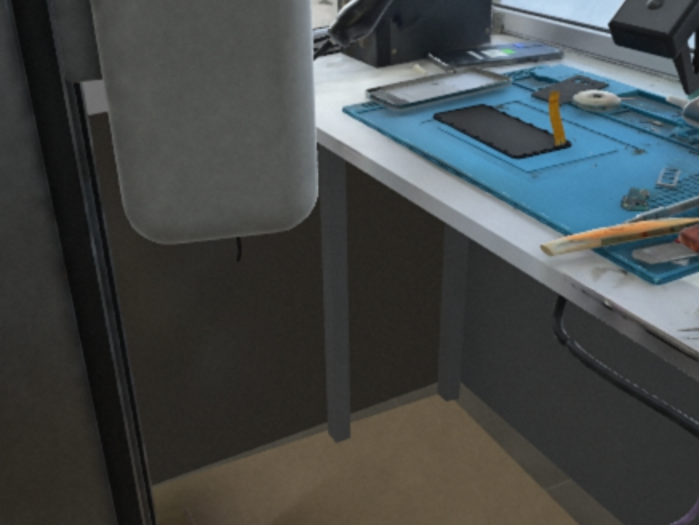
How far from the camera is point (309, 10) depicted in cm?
34.1

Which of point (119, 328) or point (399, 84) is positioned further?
point (399, 84)

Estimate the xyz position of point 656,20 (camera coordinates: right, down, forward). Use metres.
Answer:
(0.180, -0.144, 0.498)

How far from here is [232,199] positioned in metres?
0.362

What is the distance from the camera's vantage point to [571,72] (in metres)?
1.015

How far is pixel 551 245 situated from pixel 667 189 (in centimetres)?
17.0

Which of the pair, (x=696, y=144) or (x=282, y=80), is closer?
(x=282, y=80)

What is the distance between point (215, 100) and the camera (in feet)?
1.110

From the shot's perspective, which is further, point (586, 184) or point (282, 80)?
point (586, 184)

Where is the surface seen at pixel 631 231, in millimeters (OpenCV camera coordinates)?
(210, -24, 634)

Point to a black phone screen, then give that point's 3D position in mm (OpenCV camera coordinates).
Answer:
[501,128], at (157, -139, 862)

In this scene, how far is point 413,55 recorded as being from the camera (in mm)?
1111

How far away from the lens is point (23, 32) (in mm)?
347

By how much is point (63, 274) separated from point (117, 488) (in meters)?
0.154

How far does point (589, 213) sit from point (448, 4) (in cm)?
52.2

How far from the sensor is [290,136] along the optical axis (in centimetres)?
35.5

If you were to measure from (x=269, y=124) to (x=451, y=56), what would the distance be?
797 mm

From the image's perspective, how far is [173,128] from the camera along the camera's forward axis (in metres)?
0.340
